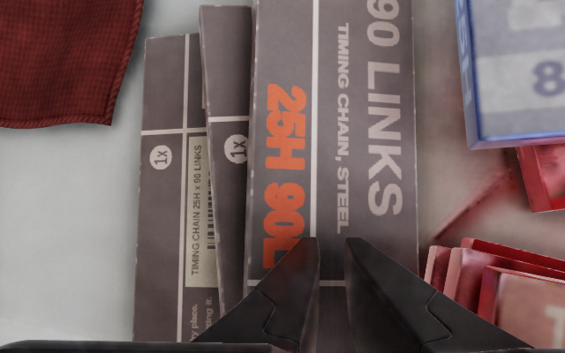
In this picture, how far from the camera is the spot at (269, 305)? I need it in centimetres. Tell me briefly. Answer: 6.9 cm from the camera.
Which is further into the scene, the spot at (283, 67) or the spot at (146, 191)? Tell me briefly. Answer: The more distant is the spot at (146, 191).
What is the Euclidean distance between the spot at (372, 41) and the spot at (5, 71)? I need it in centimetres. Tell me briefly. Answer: About 15.5 cm, straight-line.
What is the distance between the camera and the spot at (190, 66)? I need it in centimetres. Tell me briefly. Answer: It's roughly 15.1 cm from the lens.
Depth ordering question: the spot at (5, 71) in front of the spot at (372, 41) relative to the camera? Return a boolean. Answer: false
